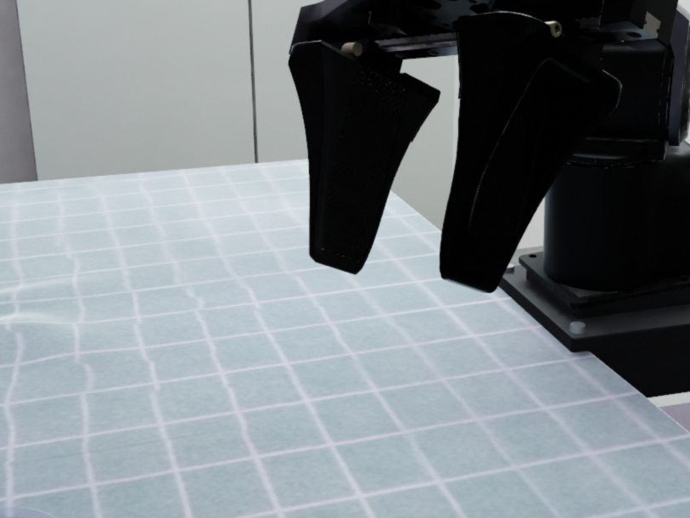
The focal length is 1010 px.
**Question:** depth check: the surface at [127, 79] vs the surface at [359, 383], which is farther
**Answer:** surface at [127, 79]

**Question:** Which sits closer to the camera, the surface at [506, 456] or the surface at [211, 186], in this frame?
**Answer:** surface at [506, 456]

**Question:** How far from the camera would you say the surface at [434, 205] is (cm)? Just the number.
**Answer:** 229.1

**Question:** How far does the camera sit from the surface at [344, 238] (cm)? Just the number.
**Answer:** 33.8

